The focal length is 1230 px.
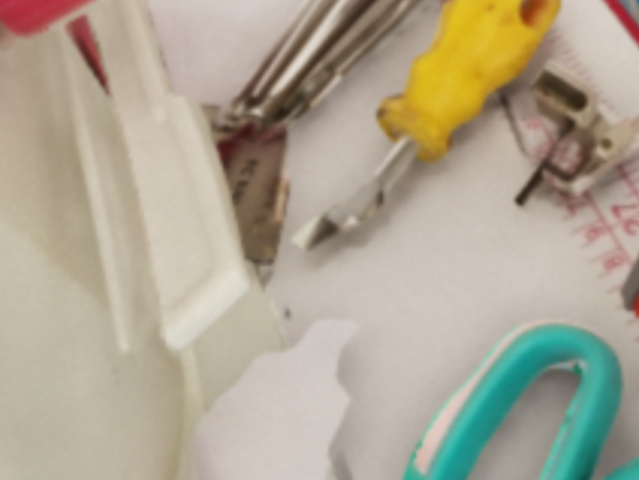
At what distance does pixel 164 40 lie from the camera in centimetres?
38.7

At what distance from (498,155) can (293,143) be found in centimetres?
5.9

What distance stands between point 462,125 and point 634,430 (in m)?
0.104

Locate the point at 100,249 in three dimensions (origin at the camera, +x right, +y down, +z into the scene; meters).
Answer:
(-0.046, 0.002, 0.266)

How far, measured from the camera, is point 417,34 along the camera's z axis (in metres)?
0.353

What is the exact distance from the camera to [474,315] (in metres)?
0.286

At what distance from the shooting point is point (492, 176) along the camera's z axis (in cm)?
31.1

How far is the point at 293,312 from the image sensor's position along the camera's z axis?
11.96 inches

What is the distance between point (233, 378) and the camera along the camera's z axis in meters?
0.296

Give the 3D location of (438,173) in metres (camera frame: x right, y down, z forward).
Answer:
(0.031, -0.017, 0.317)

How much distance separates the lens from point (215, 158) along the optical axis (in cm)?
24.1

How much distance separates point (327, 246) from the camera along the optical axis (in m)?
0.314

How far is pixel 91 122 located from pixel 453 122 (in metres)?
0.090

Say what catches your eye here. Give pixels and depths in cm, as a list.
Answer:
- yellow stubby screwdriver [495, 13]: 31.2 cm
- cream reverse lever [176, 200]: 23.5 cm
